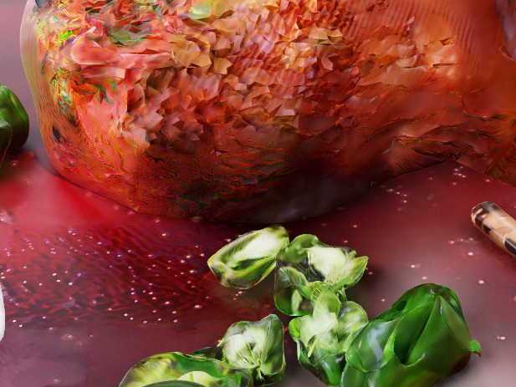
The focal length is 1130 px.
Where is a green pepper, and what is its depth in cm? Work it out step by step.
Position in the image: (422, 321)
Endpoints: (341, 386), (463, 313)
Size in pixels = sqrt((463 - 341)**2 + (386 - 313)**2) = 142 px
Real size ~ 10.9 cm
Depth = focal length * real size / size in pixels = 1130 * 10.9 / 142 = 86.7 cm
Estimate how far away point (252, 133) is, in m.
1.021
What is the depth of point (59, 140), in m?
1.179
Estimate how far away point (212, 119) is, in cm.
102.4
